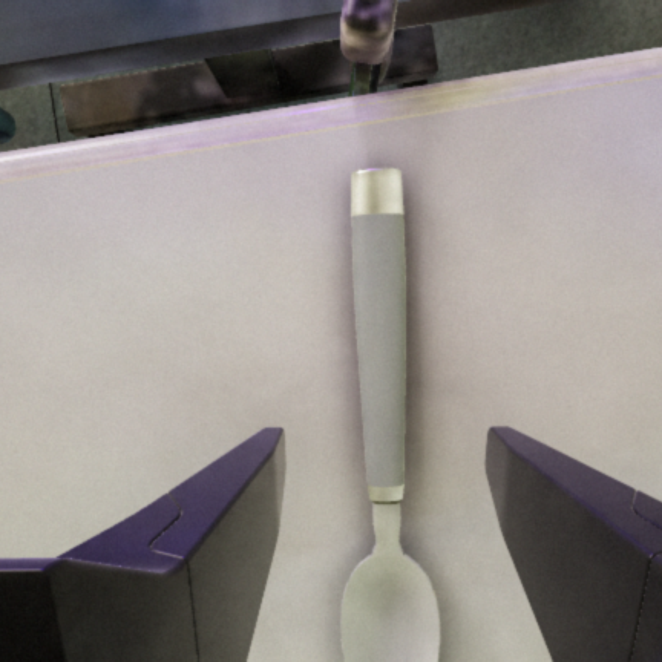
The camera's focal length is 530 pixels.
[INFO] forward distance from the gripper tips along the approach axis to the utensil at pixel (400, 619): 3.1 centimeters.
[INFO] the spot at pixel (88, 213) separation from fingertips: 11.1 centimeters.
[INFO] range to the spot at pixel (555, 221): 15.8 centimeters.
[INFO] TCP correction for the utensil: 0.8 centimeters right, 7.6 centimeters down.
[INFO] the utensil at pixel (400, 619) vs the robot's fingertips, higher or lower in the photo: Lower.
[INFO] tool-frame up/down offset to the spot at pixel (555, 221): 4.2 centimeters up.
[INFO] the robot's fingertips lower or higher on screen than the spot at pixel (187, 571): Higher.
